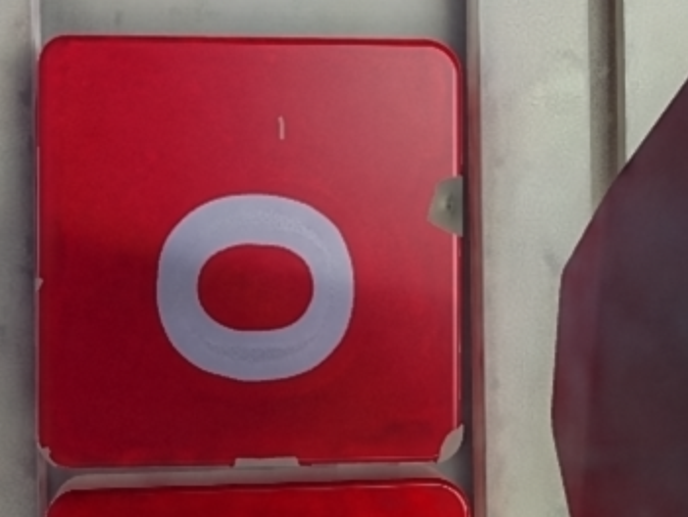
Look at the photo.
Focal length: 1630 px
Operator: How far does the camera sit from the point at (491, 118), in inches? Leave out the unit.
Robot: 5.0
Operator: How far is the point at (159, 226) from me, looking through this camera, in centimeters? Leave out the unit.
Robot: 11.9
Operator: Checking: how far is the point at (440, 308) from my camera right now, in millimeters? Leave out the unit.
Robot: 121
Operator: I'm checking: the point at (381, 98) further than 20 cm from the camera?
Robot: no
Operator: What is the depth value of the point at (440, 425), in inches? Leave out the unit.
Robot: 4.8
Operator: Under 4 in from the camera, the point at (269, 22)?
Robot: no
